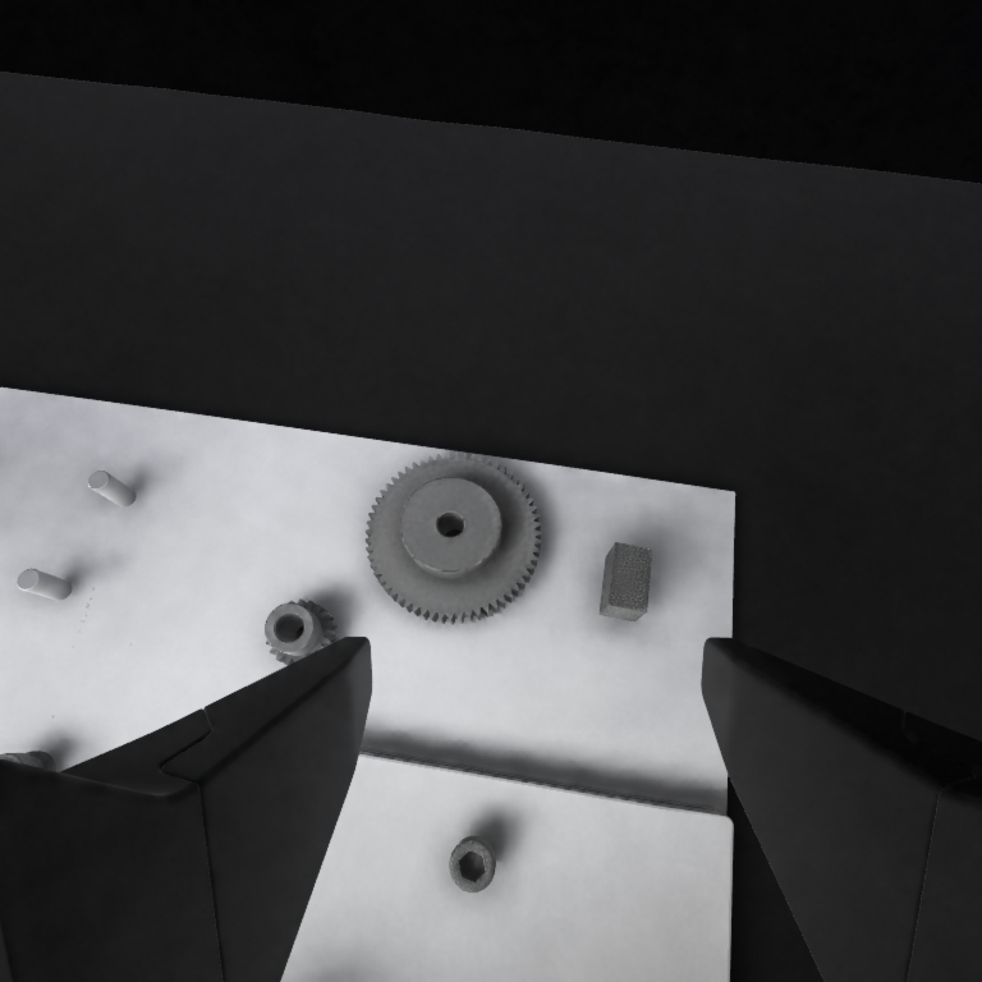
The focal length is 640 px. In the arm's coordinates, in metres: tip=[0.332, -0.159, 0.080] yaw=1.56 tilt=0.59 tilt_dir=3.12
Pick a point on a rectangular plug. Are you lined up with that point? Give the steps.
Rectangular plug: pixel (623, 588)
Spot straight below the gripper: (518, 701)
Error right in the image ≈ 0.034 m
Error up in the image ≈ 0.033 m
Image right, in the arm's axes = (cos(yaw), sin(yaw)) = (cos(1.56), sin(1.56)) = (0.011, 1.000)
Image up, in the arm's axes = (-sin(yaw), cos(yaw)) = (-1.000, 0.011)
Move = error right × image right + error up × image up = 0.034 × (0.011, 1.000) + 0.033 × (-1.000, 0.011) = (-0.033, 0.034) m
Goal = tip + move = (0.332, -0.159) + (-0.033, 0.034) = (0.299, -0.125) m
Length of the move = √((-0.033)² + 0.034²) = 0.047 m
Lined up (within 0.02 m)? 0.047 ≥ 0.02, so no
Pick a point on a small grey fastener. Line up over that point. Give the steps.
Small grey fastener: pixel (480, 858)
Spot straight below the gripper: (518, 701)
Error right in the image ≈ -0.012 m
Error up in the image ≈ -0.043 m
Image right, in the arm's axes = (cos(yaw), sin(yaw)) = (cos(1.56), sin(1.56)) = (0.011, 1.000)
Image up, in the arm's axes = (-sin(yaw), cos(yaw)) = (-1.000, 0.011)
Move = error right × image right + error up × image up = -0.012 × (0.011, 1.000) + (-0.043) × (-1.000, 0.011) = (0.043, -0.012) m
Goal = tip + move = (0.332, -0.159) + (0.043, -0.012) = (0.375, -0.171) m
Length of the move = √(0.043² + (-0.012)²) = 0.045 m
Lined up to begin with (within 0.02 m)? 0.045 ≥ 0.02, so no
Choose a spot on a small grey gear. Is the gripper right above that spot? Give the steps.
Small grey gear: pixel (317, 636)
Spot straight below the gripper: (518, 701)
Error right in the image ≈ -0.066 m
Error up in the image ≈ 0.020 m
Image right, in the arm's axes = (cos(yaw), sin(yaw)) = (cos(1.56), sin(1.56)) = (0.011, 1.000)
Image up, in the arm's axes = (-sin(yaw), cos(yaw)) = (-1.000, 0.011)
Move = error right × image right + error up × image up = -0.066 × (0.011, 1.000) + 0.020 × (-1.000, 0.011) = (-0.021, -0.066) m
Goal = tip + move = (0.332, -0.159) + (-0.021, -0.066) = (0.311, -0.225) m
Length of the move = √((-0.021)² + (-0.066)²) = 0.069 m
Lined up (within 0.02 m)? 0.069 ≥ 0.02, so no
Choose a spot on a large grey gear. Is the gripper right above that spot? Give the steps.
Large grey gear: pixel (441, 570)
Spot straight below the gripper: (518, 701)
Error right in the image ≈ -0.025 m
Error up in the image ≈ 0.041 m
Image right, in the arm's axes = (cos(yaw), sin(yaw)) = (cos(1.56), sin(1.56)) = (0.011, 1.000)
Image up, in the arm's axes = (-sin(yaw), cos(yaw)) = (-1.000, 0.011)
Move = error right × image right + error up × image up = -0.025 × (0.011, 1.000) + 0.041 × (-1.000, 0.011) = (-0.041, -0.025) m
Goal = tip + move = (0.332, -0.159) + (-0.041, -0.025) = (0.291, -0.184) m
Length of the move = √((-0.041)² + (-0.025)²) = 0.048 m
Lined up (within 0.02 m)? 0.048 ≥ 0.02, so no
